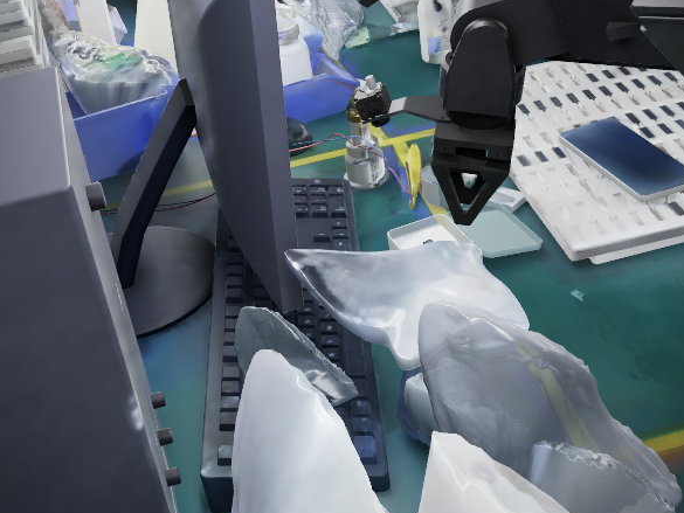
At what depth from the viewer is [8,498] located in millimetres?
707

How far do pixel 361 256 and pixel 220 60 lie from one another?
0.184 meters

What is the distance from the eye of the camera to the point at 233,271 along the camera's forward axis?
1.048 meters

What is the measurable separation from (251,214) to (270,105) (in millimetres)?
105

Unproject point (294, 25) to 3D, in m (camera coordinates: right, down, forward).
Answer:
(-0.059, -0.285, 1.385)

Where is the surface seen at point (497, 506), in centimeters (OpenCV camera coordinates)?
(7.5, 12.0, 54.3)

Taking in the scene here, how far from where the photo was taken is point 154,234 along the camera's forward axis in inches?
46.61

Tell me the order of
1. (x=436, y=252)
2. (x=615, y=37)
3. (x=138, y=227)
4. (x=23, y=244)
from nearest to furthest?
1. (x=23, y=244)
2. (x=615, y=37)
3. (x=436, y=252)
4. (x=138, y=227)

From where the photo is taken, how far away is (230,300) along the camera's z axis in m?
1.015

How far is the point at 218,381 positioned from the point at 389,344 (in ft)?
0.598

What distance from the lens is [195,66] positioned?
0.923 meters

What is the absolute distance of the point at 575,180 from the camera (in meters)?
1.147

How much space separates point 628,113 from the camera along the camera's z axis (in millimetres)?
1250

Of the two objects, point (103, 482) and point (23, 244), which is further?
point (103, 482)

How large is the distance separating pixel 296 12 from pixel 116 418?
2.960 ft

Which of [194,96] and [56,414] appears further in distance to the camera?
[194,96]

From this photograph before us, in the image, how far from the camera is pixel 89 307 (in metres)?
0.652
